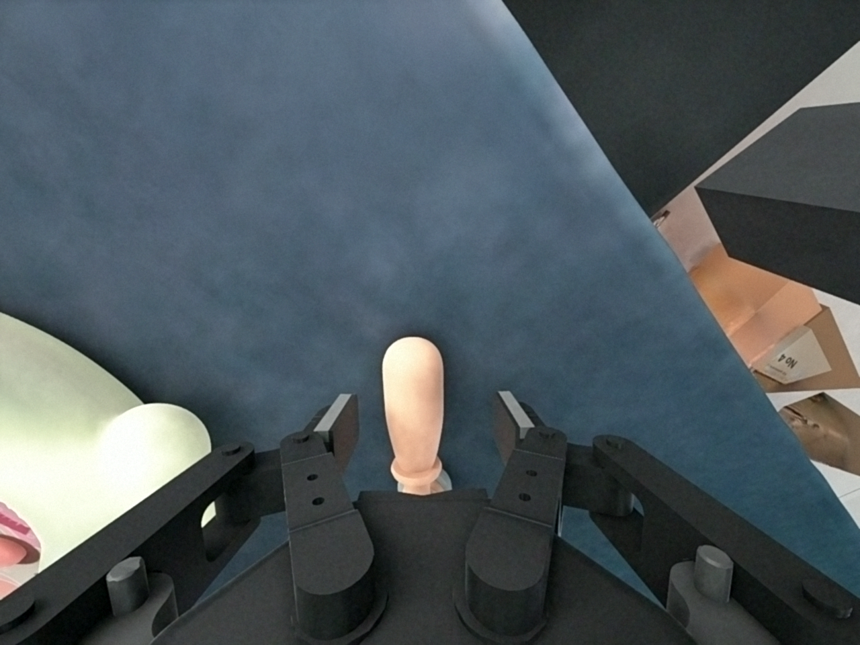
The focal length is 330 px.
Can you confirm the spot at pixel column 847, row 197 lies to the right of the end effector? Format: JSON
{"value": true}
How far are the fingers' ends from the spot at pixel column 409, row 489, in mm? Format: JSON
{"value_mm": 44}
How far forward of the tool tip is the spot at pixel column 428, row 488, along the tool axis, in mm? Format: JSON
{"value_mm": 10}
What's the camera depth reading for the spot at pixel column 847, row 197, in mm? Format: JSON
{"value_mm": 308}
